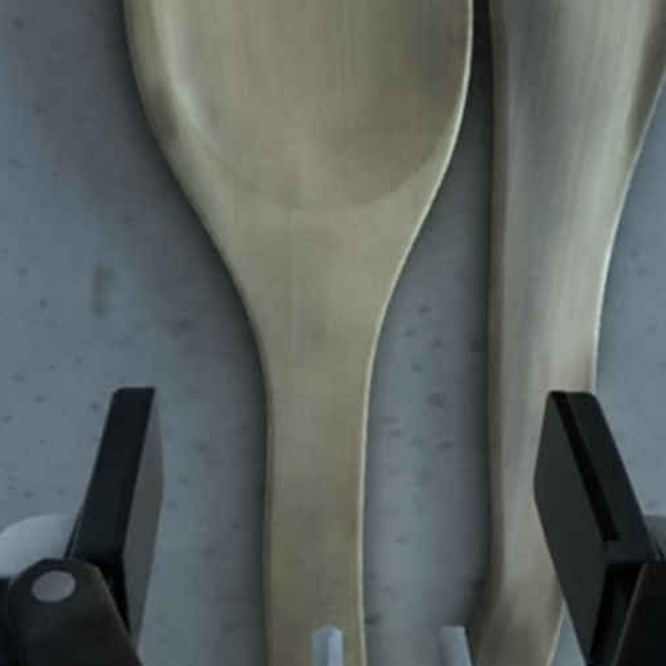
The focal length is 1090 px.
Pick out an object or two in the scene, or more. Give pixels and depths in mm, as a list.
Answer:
- light wooden utensil (244, 100): 198 mm

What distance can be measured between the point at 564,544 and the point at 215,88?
0.10 m

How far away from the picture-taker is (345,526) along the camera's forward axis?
0.25 meters

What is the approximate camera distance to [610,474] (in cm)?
15.3

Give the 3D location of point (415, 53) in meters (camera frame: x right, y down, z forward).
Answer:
(0.015, -0.052, 0.200)

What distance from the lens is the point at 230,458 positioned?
0.25m

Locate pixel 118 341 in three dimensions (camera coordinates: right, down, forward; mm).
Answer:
(-45, 2, 229)

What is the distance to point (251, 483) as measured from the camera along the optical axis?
0.828ft

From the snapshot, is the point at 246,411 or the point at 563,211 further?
the point at 246,411

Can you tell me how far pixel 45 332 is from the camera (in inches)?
8.88

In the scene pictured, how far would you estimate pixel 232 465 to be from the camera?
0.817 ft

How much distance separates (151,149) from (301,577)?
0.11 m

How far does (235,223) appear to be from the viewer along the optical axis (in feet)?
0.68

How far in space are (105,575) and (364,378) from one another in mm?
102

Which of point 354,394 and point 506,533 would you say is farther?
point 506,533

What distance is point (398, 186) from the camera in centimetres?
21.0

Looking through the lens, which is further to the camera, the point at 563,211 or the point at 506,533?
the point at 506,533

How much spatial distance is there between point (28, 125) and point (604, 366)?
0.13 m
